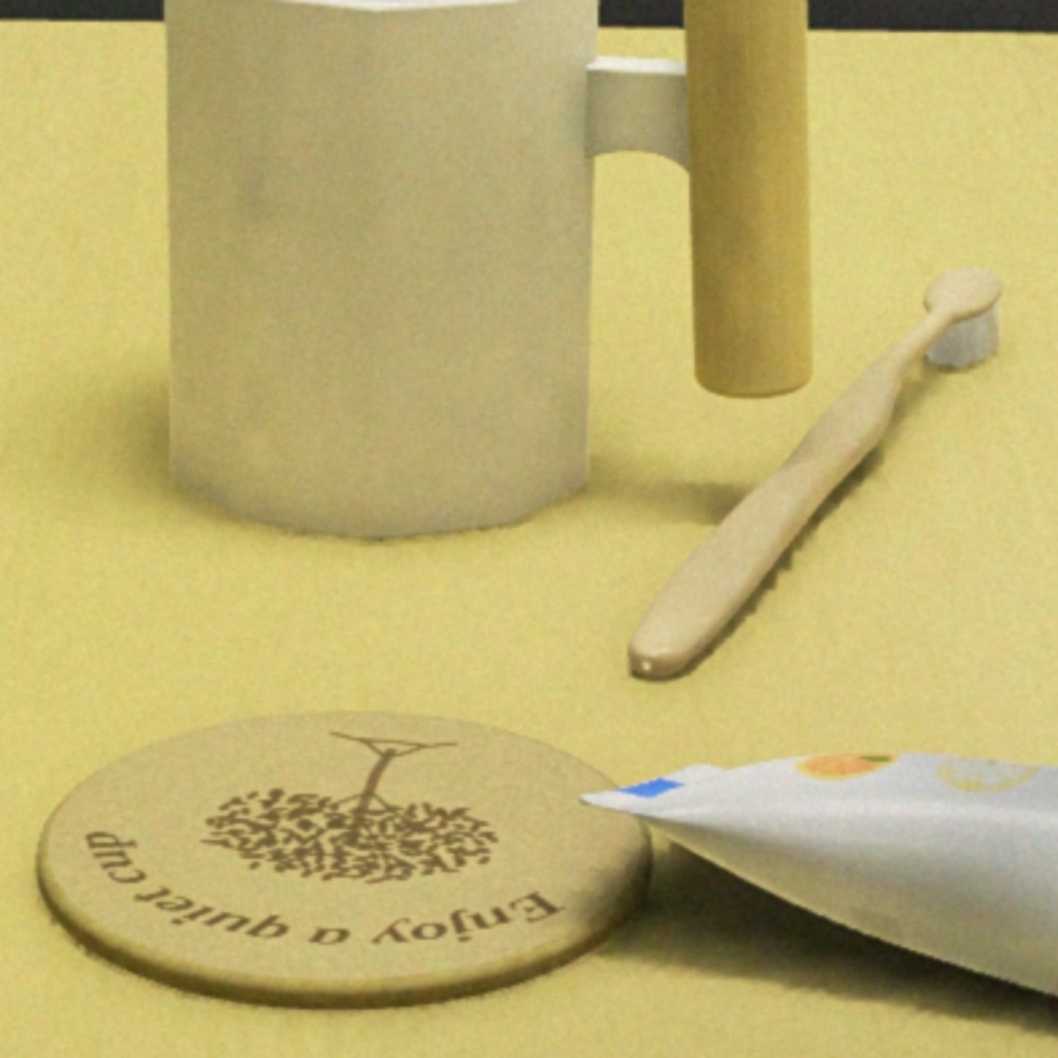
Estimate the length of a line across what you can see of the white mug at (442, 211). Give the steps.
Real size: about 12.2 cm
Opposite edges: (167, 215), (809, 207)
Apparent size = sqrt((809 - 167)^2 + (215 - 207)^2) = 642 px
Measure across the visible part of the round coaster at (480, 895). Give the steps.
Real size: about 9.9 cm
Opposite edges: (35, 860), (654, 860)
Apparent size = 654 - 35 = 619 px
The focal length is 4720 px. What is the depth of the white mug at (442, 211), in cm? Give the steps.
Depth = focal length * real size / apparent size = 4720 * 12.2 / 642 = 89.7 cm
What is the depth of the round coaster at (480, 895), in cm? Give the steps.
Depth = focal length * real size / apparent size = 4720 * 9.9 / 619 = 75.5 cm
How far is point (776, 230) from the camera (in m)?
0.89
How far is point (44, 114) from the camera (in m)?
1.13
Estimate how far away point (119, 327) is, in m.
0.99
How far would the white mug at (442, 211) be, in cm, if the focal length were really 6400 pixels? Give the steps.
Depth = focal length * real size / apparent size = 6400 * 12.2 / 642 = 121.6 cm
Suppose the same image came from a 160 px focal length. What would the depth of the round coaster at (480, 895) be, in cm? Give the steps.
Depth = focal length * real size / apparent size = 160 * 9.9 / 619 = 2.6 cm
